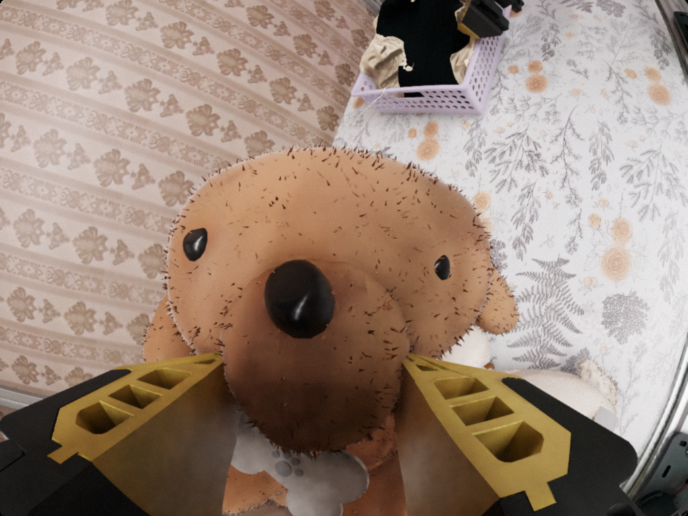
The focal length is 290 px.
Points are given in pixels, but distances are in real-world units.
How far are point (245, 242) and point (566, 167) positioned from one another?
40.0 centimetres

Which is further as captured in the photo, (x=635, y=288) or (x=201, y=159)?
(x=201, y=159)

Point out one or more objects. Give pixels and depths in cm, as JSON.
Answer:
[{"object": "brown plush dog", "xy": [372, 238], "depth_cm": 8.1}, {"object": "purple plastic laundry basket", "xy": [400, 104], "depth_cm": 48.1}]

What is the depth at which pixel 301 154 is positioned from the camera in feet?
0.314

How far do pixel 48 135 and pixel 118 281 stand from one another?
0.996 ft

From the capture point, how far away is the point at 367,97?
0.498m

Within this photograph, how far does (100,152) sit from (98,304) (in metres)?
0.275

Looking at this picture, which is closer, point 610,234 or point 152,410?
point 152,410

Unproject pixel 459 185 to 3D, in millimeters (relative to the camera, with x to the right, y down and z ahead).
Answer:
(173, -108, 408)

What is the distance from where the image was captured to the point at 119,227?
420mm

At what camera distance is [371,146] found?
562 millimetres

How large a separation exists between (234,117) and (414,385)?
0.600 m

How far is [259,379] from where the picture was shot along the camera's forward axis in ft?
0.206

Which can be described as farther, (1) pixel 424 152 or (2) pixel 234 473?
(1) pixel 424 152

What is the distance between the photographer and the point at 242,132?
53.7cm

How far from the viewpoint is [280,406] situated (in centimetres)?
6.1

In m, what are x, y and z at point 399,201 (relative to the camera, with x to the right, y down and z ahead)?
(0.017, -0.017, 0.087)

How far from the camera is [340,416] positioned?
0.062 metres
